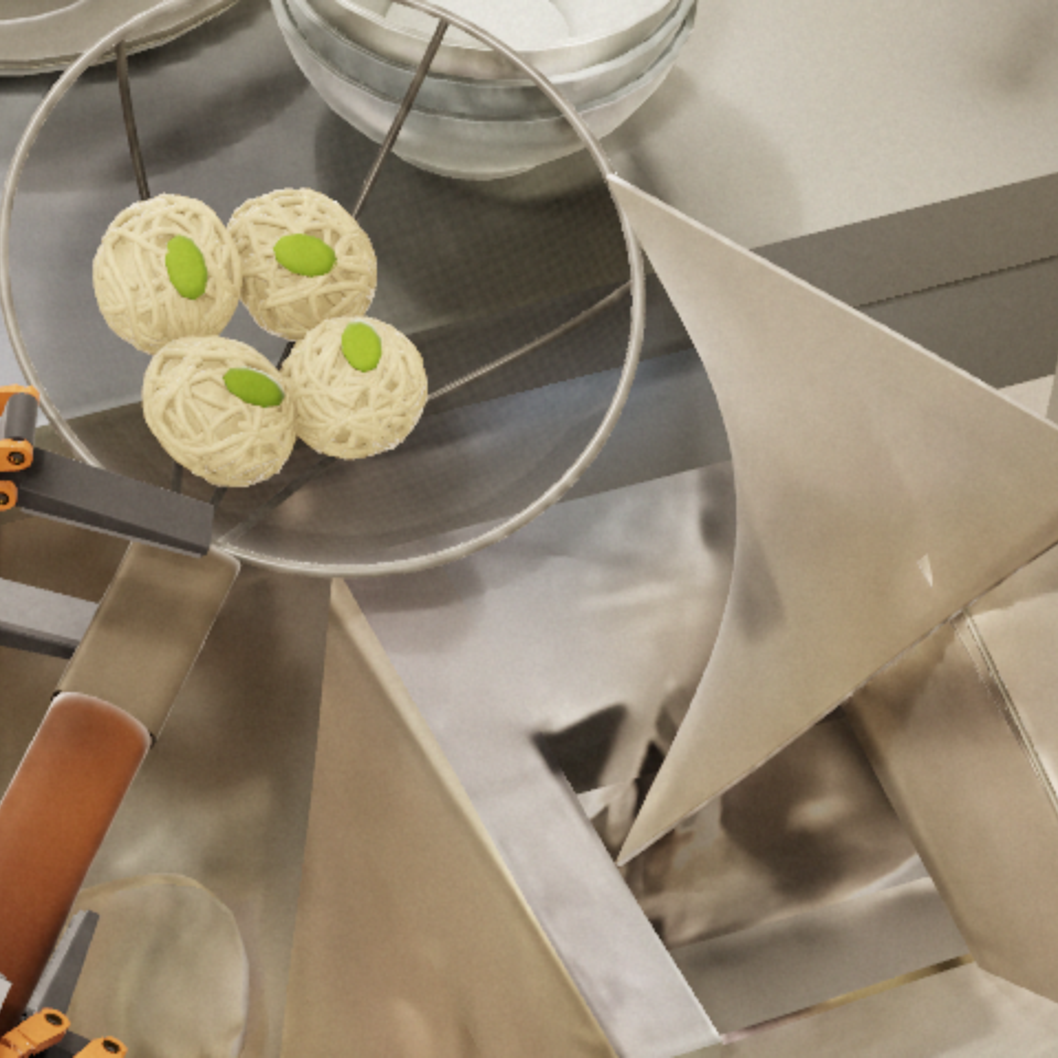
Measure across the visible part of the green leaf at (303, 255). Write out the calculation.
Actual size ≈ 2.2 cm
Edge pixels: (275, 255), (336, 255)
Size in the image = 336 − 275 = 61 px
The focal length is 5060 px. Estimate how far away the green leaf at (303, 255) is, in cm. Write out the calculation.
Distance = focal length × actual size ÷ size in the image = 5060 × 2.2 ÷ 61 = 182.5 cm
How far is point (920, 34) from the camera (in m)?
2.082
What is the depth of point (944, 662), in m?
1.566
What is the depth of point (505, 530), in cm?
175.4
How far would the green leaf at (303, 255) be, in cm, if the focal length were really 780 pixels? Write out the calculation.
Distance = focal length × actual size ÷ size in the image = 780 × 2.2 ÷ 61 = 28.1 cm
